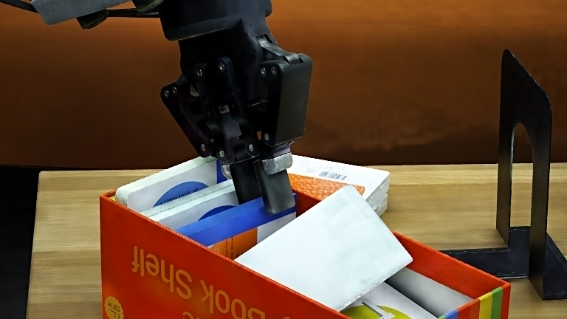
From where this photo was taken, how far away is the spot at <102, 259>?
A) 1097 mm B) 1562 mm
A
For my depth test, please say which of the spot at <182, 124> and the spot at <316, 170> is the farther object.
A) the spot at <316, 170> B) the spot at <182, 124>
A
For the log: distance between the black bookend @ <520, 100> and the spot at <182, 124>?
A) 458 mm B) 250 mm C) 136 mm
B
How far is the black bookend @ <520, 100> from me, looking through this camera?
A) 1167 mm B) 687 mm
A
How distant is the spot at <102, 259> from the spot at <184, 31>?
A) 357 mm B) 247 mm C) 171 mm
C
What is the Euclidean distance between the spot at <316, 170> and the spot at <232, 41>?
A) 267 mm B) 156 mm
A
